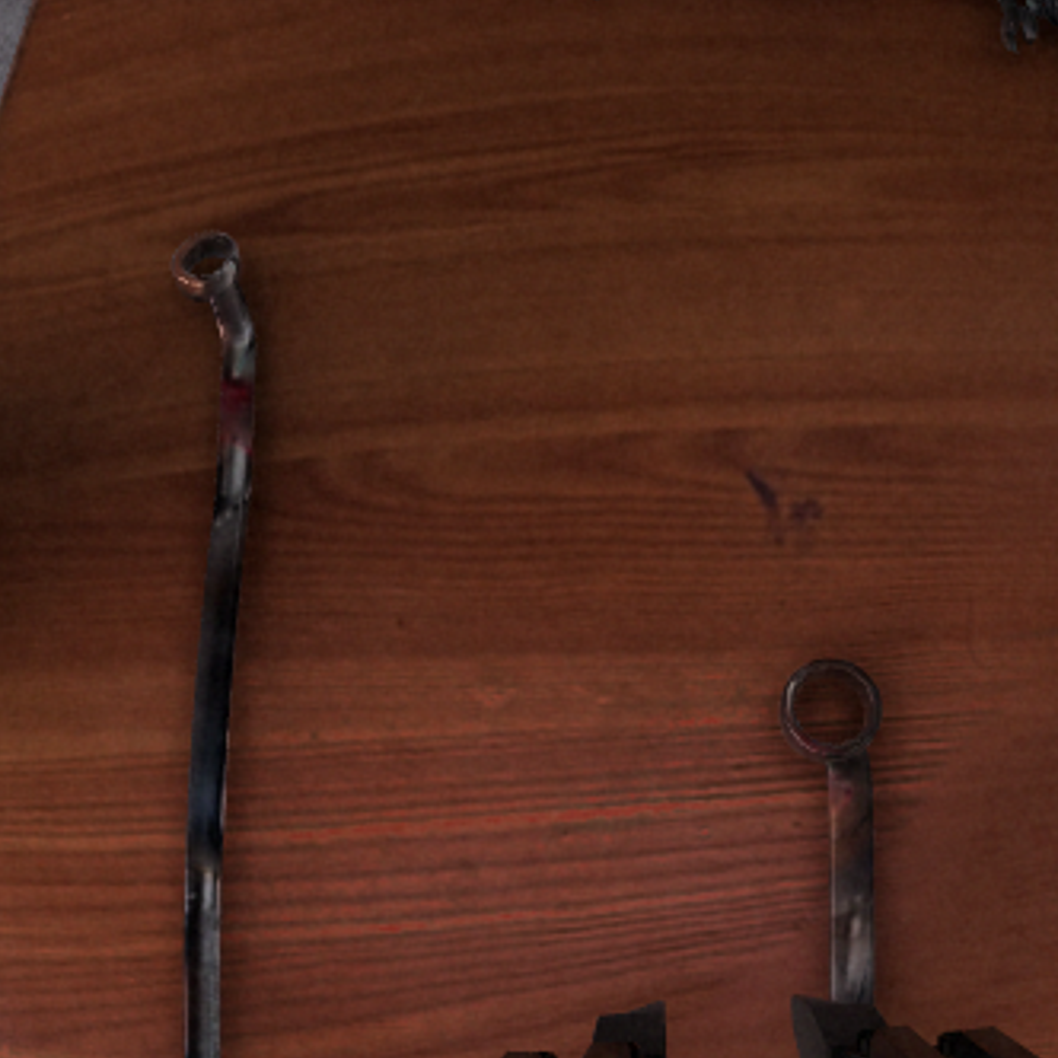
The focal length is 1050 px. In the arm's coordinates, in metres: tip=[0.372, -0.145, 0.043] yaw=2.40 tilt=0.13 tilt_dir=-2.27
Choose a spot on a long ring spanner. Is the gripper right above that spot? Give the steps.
Long ring spanner: at (231, 479)
Where the gripper would land: (717, 968)
Error right in the picture ≈ -0.141 m
Error up in the picture ≈ 0.147 m
Picture right, in the arm's axes = (cos(yaw), sin(yaw)) = (cos(2.40), sin(2.40)) = (-0.737, 0.675)
Picture up, in the arm's axes = (-sin(yaw), cos(yaw)) = (-0.675, -0.737)
Move = error right * picture right + error up * picture up = -0.141 * (-0.737, 0.675) + 0.147 * (-0.675, -0.737) = (0.005, -0.204) m
Goal = tip + move = (0.372, -0.145) + (0.005, -0.204) = (0.377, -0.349) m
Length of the move = sqrt(0.005^2 + (-0.204)^2) = 0.204 m
Lined up (within 0.02 m)? 0.204 >= 0.02, so no
